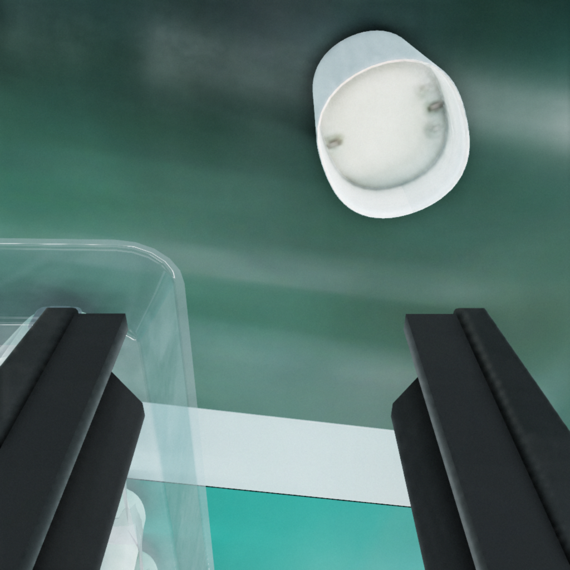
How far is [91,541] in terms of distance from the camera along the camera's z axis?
7.0 cm

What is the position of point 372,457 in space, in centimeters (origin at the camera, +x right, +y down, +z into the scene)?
(3.2, 6.4, 20.2)

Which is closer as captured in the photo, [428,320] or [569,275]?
[428,320]

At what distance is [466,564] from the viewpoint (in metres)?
0.06

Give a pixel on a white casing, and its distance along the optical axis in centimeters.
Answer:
(395,126), 11.2 centimeters

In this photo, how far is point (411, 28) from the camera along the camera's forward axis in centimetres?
12.3

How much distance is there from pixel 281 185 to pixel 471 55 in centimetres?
5.4

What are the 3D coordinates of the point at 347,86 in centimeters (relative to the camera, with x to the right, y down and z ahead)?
(1.2, -3.9, 10.7)

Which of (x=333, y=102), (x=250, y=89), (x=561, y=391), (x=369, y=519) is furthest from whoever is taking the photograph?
(x=369, y=519)

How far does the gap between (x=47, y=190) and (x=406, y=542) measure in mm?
196

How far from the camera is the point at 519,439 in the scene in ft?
0.20

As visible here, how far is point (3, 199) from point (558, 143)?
0.477 ft

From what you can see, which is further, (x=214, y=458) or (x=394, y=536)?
(x=394, y=536)

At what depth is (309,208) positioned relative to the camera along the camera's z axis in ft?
0.48

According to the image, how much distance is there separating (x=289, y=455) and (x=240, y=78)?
0.439 feet

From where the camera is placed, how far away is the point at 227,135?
0.14 metres

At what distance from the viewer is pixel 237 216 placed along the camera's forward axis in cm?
14.9

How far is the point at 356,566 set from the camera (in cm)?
24.1
